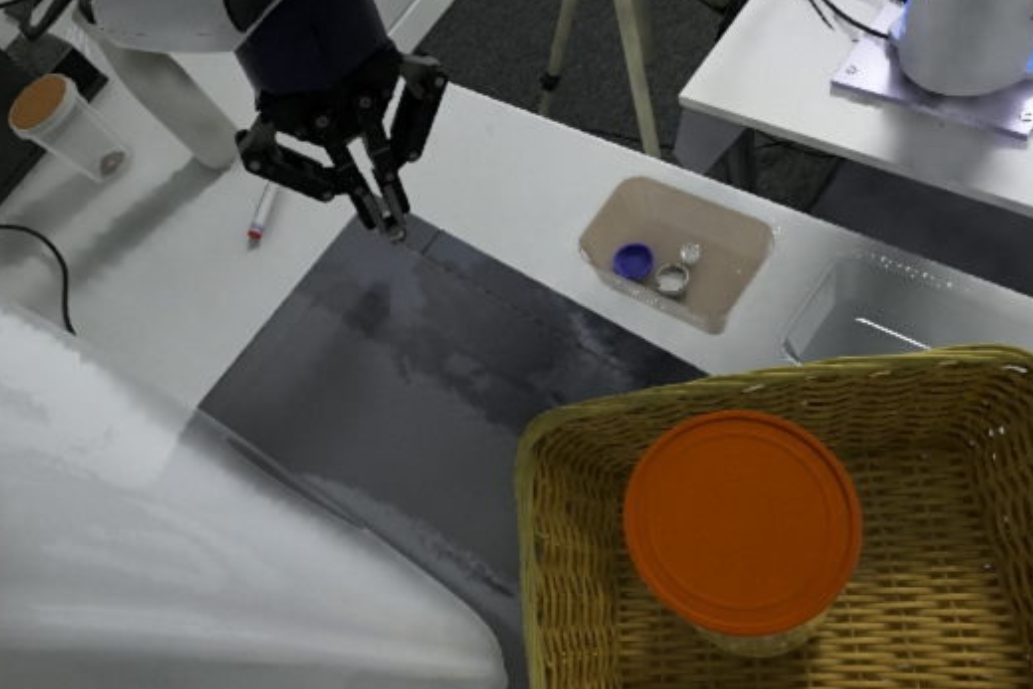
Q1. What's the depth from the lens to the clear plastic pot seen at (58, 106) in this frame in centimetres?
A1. 100.0 centimetres

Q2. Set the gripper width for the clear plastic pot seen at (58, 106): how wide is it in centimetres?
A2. 8.6 centimetres

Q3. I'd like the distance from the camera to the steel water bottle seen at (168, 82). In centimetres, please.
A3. 91.9 centimetres

